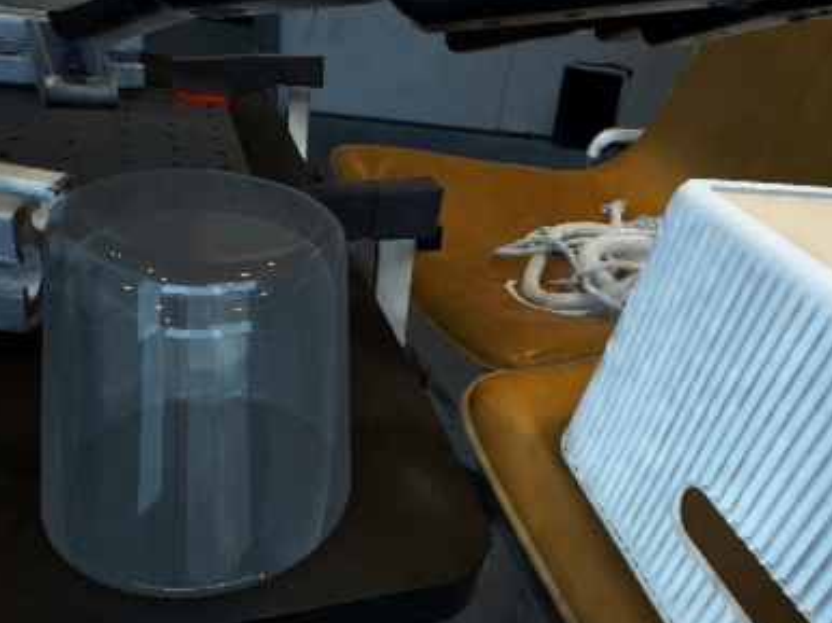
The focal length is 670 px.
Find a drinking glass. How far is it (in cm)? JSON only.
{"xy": [227, 369], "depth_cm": 13.0}
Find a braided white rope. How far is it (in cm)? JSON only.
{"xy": [580, 305], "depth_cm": 51.0}
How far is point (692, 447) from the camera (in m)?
0.271
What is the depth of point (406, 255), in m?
0.296
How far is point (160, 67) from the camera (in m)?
0.566
